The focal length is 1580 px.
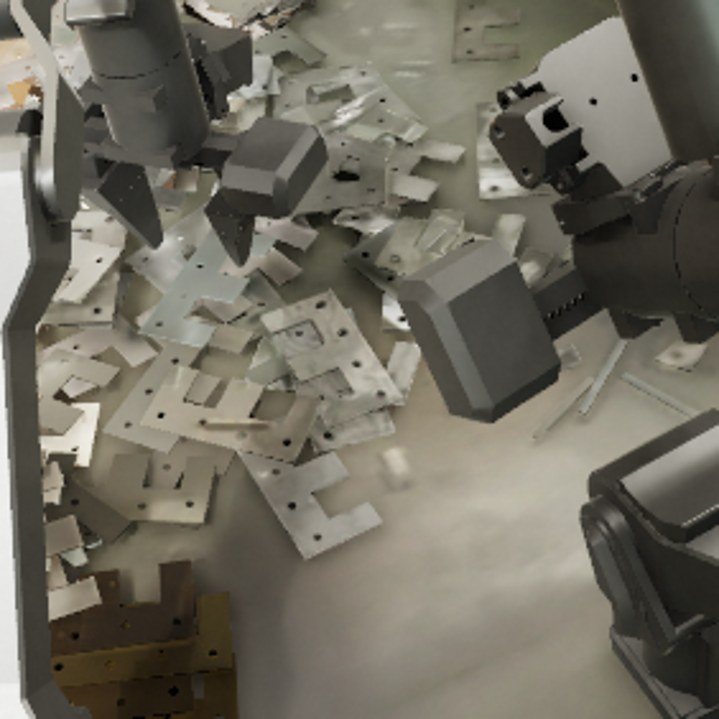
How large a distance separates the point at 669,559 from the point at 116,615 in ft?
1.043

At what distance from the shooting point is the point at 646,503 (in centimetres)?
67.3

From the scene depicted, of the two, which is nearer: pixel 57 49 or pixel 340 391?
pixel 340 391

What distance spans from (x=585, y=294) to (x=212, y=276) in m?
0.443

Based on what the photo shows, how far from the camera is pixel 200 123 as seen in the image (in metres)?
0.910

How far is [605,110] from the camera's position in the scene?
0.577m

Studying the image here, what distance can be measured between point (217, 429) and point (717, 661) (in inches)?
13.32

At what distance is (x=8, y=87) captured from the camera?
1181mm

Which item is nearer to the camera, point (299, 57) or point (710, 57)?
point (710, 57)

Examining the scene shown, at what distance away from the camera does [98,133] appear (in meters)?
0.947

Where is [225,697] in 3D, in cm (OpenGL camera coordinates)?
(-6.9, -17.5, -81.1)

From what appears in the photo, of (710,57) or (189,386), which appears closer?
(710,57)

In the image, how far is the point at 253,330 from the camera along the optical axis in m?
0.990

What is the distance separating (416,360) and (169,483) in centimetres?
16.7

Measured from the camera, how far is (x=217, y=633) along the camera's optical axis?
32.85 inches

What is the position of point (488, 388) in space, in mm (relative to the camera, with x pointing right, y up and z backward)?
(48, -11, -587)

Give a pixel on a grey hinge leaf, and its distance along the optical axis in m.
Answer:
[215,251], 1.037 m

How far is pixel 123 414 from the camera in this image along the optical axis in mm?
954
